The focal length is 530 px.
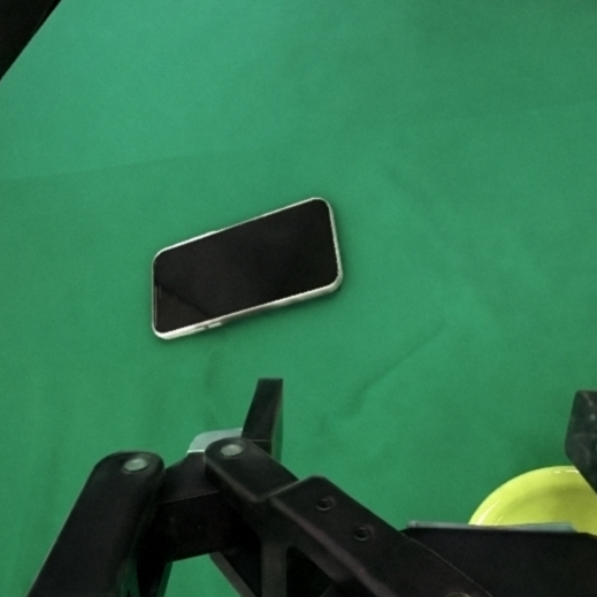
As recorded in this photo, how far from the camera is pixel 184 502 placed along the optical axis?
0.103 m

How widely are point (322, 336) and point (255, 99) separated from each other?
0.740 ft

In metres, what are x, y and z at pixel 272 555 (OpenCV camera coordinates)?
(-0.005, 0.045, 0.090)

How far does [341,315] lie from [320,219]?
0.071 meters

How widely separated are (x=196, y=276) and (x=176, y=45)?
263mm

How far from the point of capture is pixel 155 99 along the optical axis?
0.505 meters

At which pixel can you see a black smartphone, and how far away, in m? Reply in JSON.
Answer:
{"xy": [196, 283], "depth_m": 0.391}

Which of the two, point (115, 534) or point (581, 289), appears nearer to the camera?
point (115, 534)

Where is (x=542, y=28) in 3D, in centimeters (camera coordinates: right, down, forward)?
(16.9, -18.6, 36.9)

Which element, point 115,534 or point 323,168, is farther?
point 323,168

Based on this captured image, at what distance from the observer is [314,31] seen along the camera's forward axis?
45.6 cm

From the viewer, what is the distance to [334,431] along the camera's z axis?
312mm

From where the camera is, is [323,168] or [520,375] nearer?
[520,375]

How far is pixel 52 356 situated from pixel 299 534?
401 millimetres

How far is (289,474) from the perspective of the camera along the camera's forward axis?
0.331 feet

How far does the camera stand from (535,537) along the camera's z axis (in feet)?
0.285

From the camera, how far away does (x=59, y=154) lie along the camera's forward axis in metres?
0.532

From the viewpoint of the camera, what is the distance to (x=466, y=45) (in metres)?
0.389
